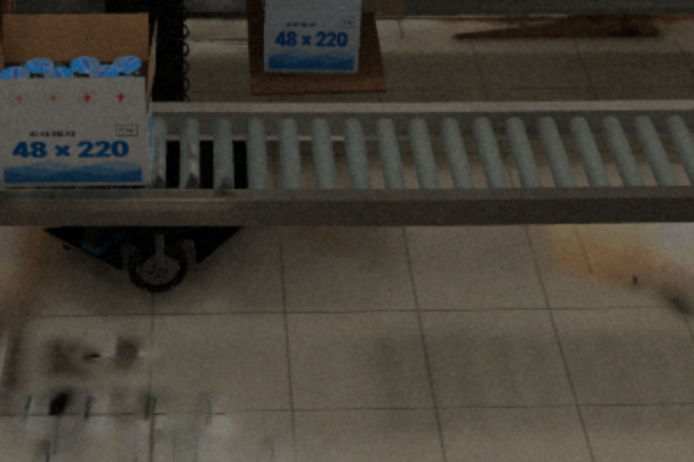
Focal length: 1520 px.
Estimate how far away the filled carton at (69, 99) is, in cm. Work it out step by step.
Actual size ≈ 36.6 cm
Edges: (69, 14), (69, 185)
Apparent size = 185 − 14 = 171 px
Depth = focal length × actual size / apparent size = 1520 × 36.6 / 171 = 325.3 cm
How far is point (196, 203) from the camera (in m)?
3.118
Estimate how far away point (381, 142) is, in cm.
331.7
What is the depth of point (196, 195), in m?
3.129
